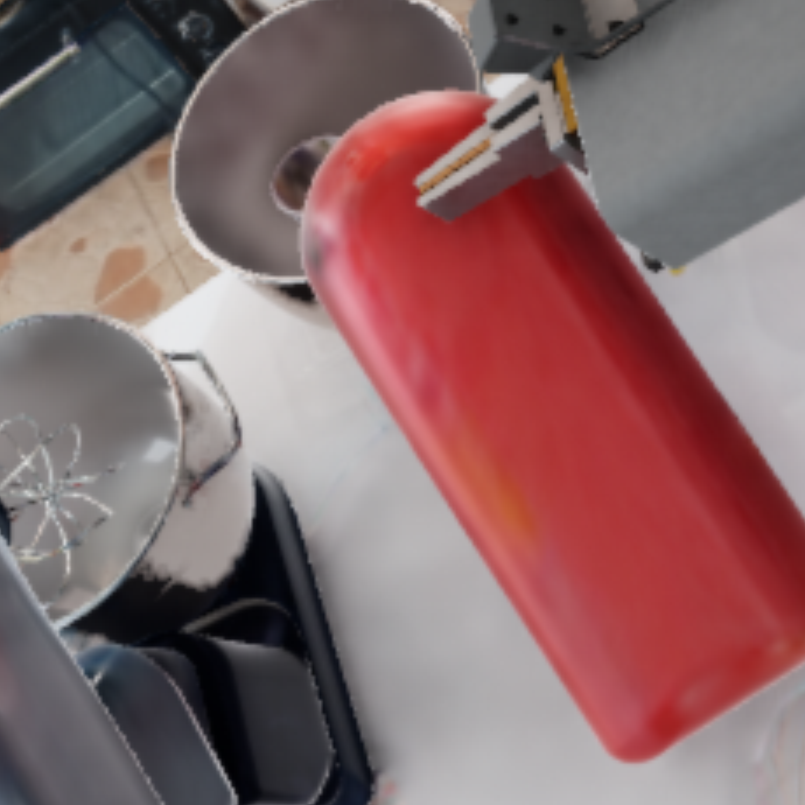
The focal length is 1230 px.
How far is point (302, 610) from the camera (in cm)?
84.5
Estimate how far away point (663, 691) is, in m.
0.481
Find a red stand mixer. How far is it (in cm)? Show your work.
Position in the image: (701, 589)
Opposite edges: (371, 112), (747, 699)
Apparent size = √((747 − 371)² + (699 − 112)²) = 697 px
True size ≈ 27.5 cm
Depth = focal length × true size ÷ apparent size = 1230 × 27.5 ÷ 697 = 48.5 cm
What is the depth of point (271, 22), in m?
0.856
